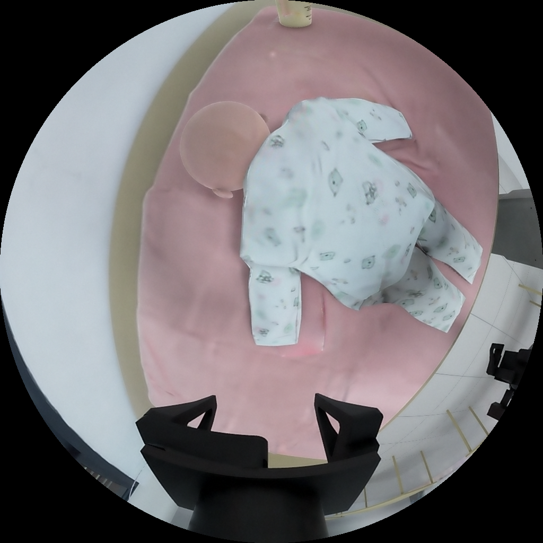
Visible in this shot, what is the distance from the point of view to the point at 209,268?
281 millimetres

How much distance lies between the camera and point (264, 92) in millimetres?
207

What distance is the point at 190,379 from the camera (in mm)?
346

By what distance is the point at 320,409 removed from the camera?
0.124 m

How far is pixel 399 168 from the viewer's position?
0.554 feet

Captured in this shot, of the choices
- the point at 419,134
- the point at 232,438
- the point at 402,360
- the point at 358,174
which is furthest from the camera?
the point at 402,360

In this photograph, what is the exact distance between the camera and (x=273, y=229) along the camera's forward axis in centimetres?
18.4

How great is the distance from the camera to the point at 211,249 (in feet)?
0.899

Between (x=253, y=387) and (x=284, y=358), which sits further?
(x=253, y=387)

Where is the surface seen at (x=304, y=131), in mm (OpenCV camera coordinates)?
(33, -139, 148)

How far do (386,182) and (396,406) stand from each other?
468mm

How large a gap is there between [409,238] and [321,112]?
0.557ft

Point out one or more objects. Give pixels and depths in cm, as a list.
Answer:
- white patterned baby clothes [316, 157]: 14.5 cm

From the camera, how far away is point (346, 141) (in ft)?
0.482

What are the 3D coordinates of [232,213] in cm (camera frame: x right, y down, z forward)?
(-5.6, -8.3, 25.8)

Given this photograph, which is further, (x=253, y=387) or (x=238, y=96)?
(x=253, y=387)

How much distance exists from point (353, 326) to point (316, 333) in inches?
2.37

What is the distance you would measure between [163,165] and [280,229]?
26.0cm
